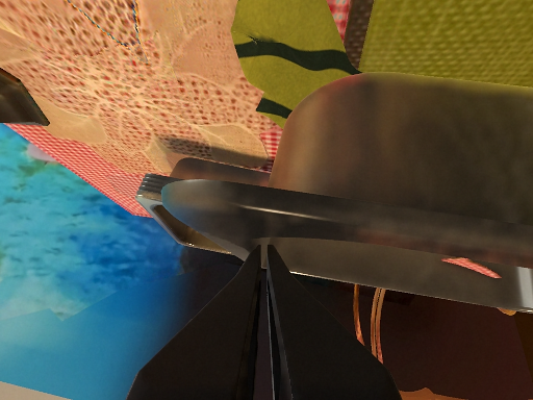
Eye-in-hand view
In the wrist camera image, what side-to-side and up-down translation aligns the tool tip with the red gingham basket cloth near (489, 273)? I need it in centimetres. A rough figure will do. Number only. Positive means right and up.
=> (+26, -12)
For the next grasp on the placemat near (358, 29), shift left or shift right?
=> right
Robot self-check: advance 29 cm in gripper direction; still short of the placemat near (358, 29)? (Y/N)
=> N
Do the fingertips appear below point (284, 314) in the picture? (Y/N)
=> N
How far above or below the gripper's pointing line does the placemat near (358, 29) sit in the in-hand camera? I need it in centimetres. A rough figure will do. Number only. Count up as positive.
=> +11
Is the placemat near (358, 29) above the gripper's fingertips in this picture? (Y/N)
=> Y
